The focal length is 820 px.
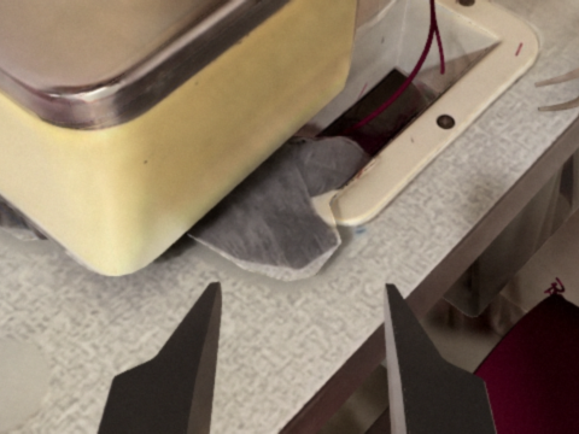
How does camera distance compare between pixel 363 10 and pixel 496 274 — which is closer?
pixel 363 10

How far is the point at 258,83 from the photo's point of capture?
22.0 centimetres

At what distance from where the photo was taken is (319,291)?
0.244m

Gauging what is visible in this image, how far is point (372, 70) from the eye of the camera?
1.118ft

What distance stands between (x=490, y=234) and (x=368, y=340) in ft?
0.240

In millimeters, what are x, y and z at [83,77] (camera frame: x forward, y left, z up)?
(177, 44, 30)

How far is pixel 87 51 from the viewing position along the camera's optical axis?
18.1cm

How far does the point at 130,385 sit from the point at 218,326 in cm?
3.3

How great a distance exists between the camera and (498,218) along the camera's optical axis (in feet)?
0.920

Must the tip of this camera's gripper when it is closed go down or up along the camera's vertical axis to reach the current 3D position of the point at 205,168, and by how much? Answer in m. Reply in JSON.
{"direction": "up", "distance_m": 0.027}

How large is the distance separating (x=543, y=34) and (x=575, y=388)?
17.6 centimetres

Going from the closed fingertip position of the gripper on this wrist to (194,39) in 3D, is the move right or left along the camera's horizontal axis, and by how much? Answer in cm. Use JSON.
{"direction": "left", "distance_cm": 2.4}

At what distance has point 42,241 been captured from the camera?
0.255 metres

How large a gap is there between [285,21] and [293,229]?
2.59 inches

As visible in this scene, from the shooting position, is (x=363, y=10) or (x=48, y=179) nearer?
(x=48, y=179)

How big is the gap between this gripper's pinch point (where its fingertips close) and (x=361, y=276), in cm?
9.2

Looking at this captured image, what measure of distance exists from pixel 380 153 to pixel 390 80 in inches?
3.69

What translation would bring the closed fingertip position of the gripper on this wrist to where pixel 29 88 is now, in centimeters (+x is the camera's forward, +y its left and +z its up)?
(1.9, 5.8, 4.1)

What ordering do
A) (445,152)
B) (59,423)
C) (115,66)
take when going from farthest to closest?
(445,152) > (59,423) > (115,66)

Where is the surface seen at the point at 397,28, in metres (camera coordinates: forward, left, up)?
(0.336, -0.044, 0.077)

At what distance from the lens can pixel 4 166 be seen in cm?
22.2

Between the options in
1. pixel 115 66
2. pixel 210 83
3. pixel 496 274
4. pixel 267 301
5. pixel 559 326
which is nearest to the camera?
pixel 115 66

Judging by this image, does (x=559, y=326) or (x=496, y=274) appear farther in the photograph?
(x=496, y=274)

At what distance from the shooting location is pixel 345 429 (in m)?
0.946

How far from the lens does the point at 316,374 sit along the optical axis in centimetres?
22.9

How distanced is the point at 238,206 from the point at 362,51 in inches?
4.02

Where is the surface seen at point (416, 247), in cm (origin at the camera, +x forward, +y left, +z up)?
(25.3, -3.9, -1.0)
